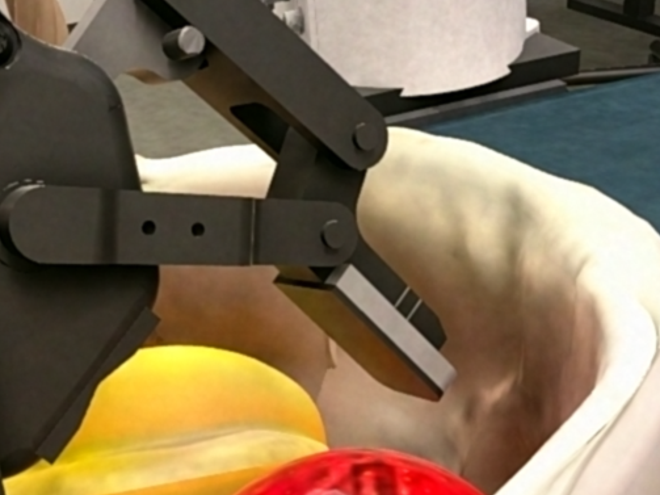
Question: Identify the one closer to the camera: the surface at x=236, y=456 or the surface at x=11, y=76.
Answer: the surface at x=11, y=76

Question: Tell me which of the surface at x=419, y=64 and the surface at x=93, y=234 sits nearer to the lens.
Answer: the surface at x=93, y=234

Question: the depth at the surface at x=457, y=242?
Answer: about 236mm

